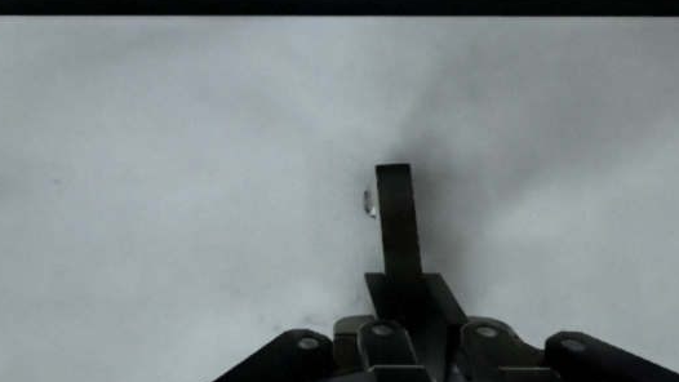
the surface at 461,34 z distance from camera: 22 centimeters
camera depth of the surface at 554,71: 21 centimeters
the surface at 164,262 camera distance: 19 centimeters
